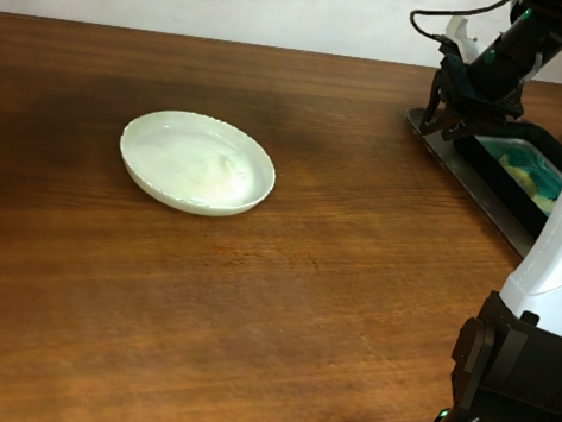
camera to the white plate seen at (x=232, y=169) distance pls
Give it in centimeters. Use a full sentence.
The distance from the camera to the white plate seen at (x=232, y=169) is 84.2 cm.
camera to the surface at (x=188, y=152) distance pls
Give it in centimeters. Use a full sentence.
The distance from the camera to the surface at (x=188, y=152) is 83.9 cm.
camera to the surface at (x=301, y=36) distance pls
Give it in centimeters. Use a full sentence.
The distance from the camera to the surface at (x=301, y=36) is 117.6 cm.
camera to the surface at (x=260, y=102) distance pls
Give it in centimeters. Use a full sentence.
The distance from the camera to the surface at (x=260, y=102) is 100.3 cm.
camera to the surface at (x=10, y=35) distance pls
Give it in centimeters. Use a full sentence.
The distance from the camera to the surface at (x=10, y=35) is 92.2 cm.
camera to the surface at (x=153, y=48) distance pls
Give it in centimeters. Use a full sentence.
The distance from the camera to the surface at (x=153, y=48) is 102.7 cm.
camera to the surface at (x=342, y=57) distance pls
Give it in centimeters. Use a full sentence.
In camera coordinates, the surface at (x=342, y=57) has a depth of 122.8 cm.
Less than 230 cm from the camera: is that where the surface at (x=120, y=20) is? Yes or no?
yes
